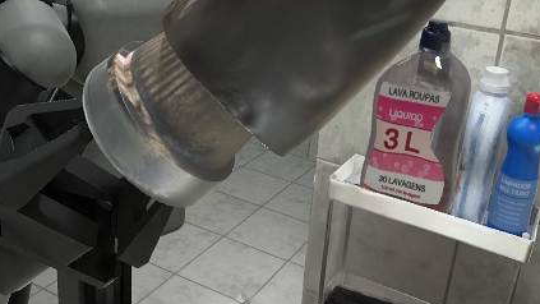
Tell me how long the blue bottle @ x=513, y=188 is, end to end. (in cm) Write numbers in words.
Nineteen centimetres.
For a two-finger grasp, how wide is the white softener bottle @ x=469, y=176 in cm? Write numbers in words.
Six centimetres.
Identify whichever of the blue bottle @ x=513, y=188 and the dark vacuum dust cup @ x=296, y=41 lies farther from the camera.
The blue bottle.
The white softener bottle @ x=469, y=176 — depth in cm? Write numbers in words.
Eighty-six centimetres.
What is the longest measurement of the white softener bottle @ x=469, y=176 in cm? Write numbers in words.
Twenty-one centimetres.
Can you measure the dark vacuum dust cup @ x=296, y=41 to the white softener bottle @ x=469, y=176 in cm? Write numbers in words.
Sixty-eight centimetres.
